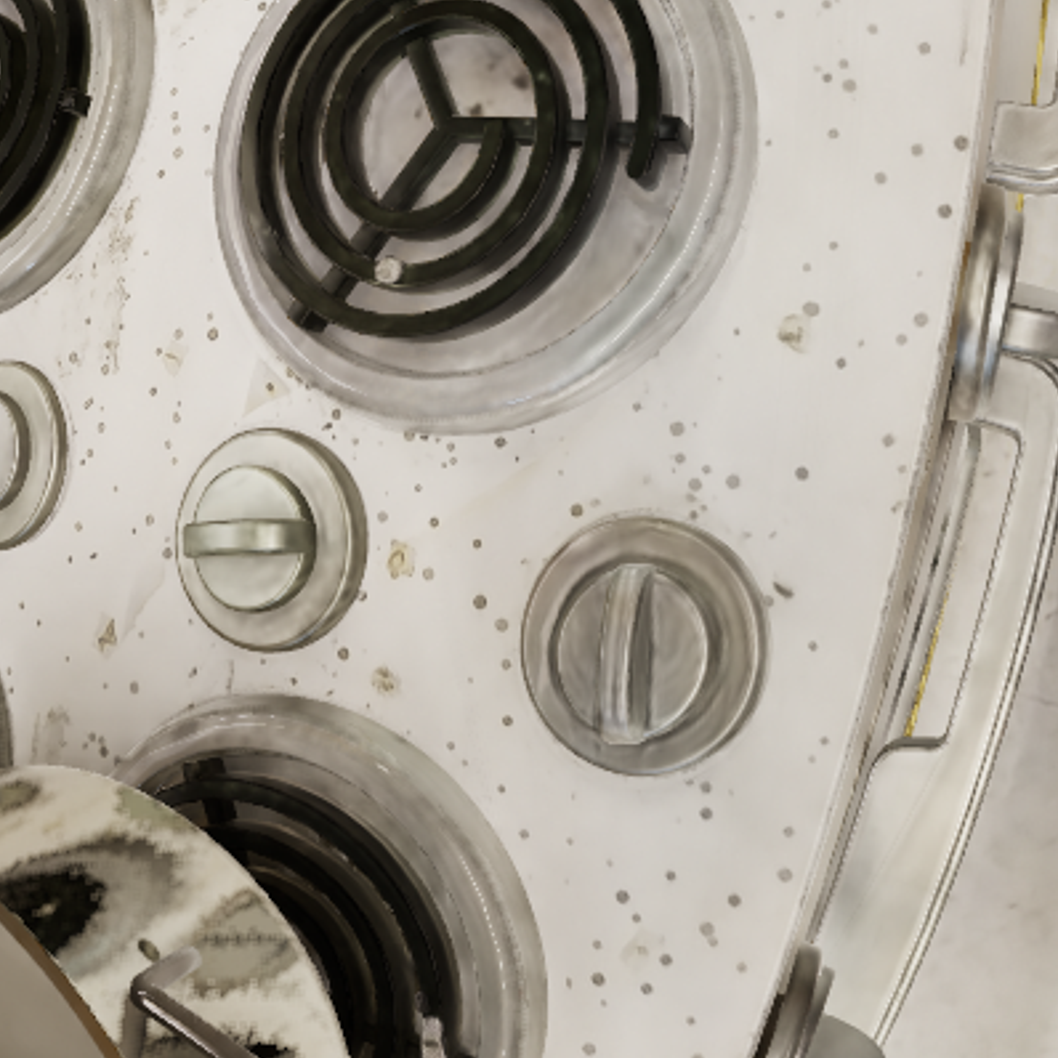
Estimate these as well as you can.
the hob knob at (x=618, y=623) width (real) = 3.5 cm
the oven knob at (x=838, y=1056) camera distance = 26.2 cm
